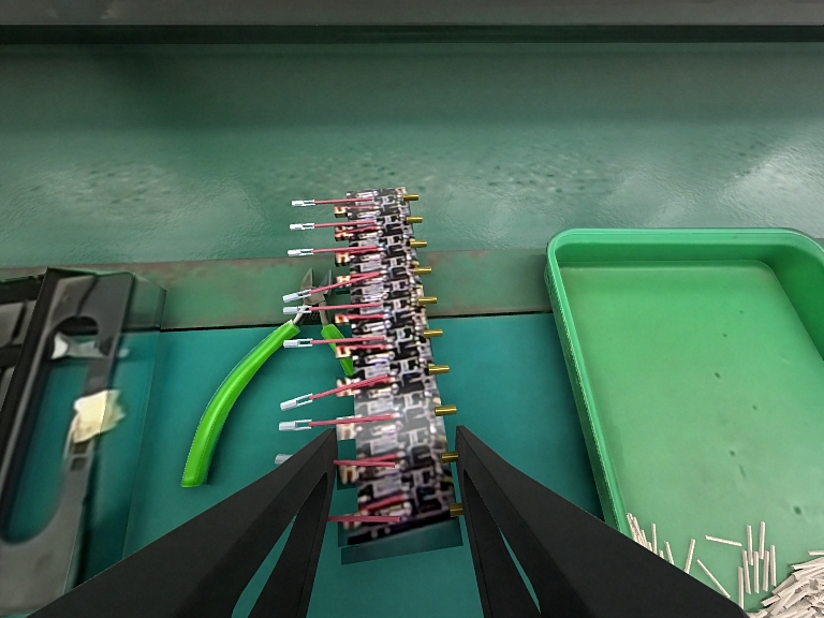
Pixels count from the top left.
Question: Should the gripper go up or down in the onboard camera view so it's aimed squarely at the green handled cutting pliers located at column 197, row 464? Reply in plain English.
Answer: Should be down.

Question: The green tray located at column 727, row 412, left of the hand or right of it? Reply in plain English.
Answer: My answer: right.

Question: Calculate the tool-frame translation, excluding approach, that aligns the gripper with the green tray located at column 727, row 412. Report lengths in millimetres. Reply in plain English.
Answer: Go 171 millimetres right and 15 millimetres down.

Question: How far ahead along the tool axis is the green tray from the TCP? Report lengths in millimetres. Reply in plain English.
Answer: Around 32 millimetres forward.

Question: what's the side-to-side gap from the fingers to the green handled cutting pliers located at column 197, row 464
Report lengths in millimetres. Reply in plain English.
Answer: Roughly 92 millimetres left.

